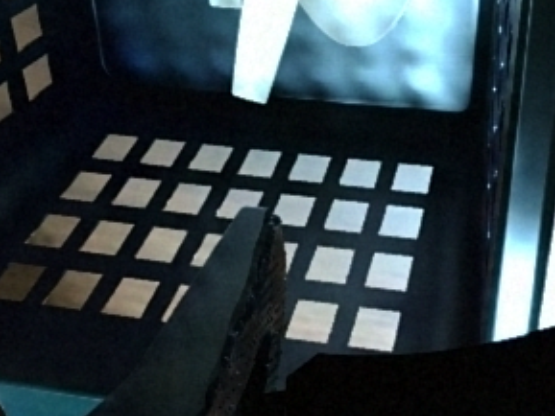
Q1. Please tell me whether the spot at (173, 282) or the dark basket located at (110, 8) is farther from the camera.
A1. dark basket located at (110, 8)

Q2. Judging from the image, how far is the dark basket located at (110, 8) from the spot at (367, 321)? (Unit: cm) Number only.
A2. 11.3

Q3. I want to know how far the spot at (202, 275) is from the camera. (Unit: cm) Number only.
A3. 9.8

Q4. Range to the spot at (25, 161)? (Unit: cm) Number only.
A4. 20.3

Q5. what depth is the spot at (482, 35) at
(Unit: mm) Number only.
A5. 188

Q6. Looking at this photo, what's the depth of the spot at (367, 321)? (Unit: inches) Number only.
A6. 10.0

